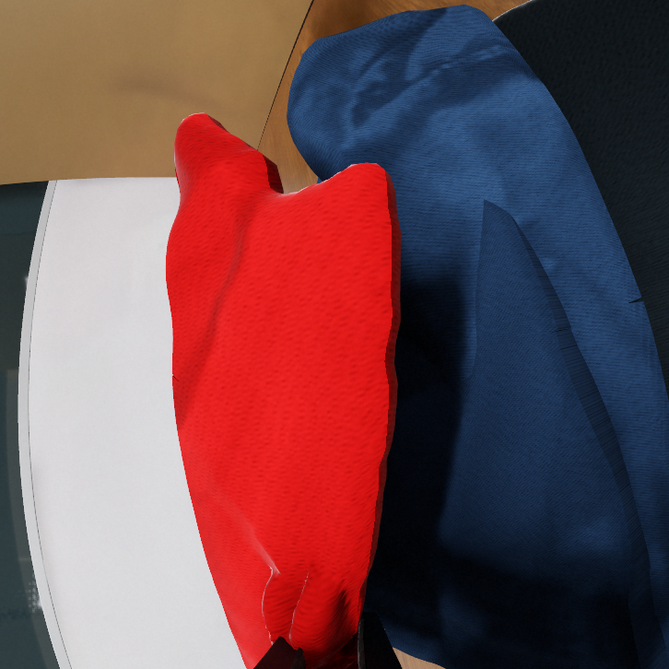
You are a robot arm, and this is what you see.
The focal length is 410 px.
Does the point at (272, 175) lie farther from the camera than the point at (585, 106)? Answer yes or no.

No

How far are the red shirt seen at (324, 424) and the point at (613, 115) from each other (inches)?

5.9

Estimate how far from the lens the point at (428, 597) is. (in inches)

5.6

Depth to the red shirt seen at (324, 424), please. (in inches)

2.6

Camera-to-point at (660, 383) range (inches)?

3.4

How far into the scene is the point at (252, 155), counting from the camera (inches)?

2.9

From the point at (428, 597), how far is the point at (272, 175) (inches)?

6.3

